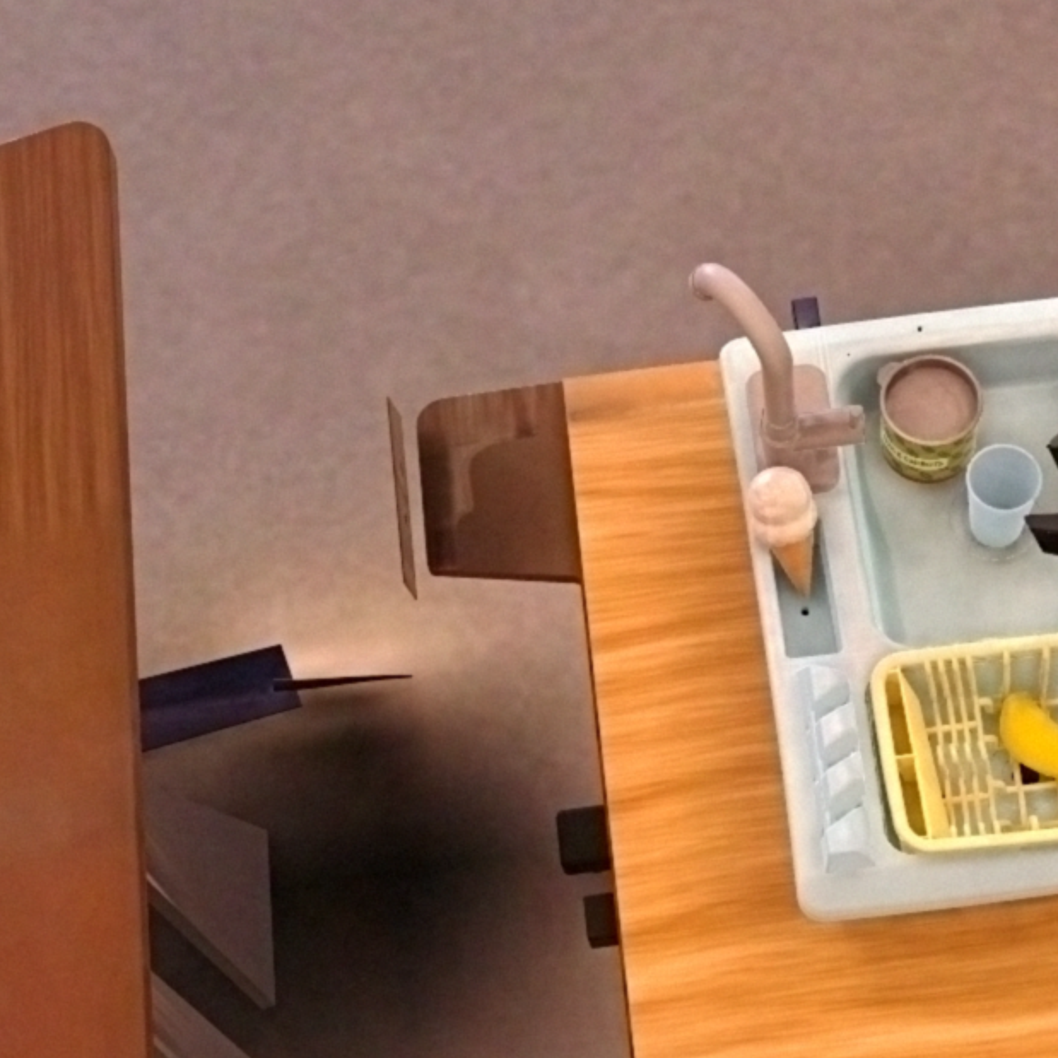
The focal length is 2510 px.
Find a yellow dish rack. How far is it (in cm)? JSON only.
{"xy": [911, 792], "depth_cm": 153.5}
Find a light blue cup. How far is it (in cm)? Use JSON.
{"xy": [1007, 470], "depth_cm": 160.2}
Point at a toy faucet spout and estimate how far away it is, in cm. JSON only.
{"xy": [768, 347], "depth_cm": 145.1}
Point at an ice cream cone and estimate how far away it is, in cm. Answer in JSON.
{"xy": [790, 494], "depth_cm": 152.6}
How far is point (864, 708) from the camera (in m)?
1.522
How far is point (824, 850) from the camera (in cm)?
147.8
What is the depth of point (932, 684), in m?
1.539
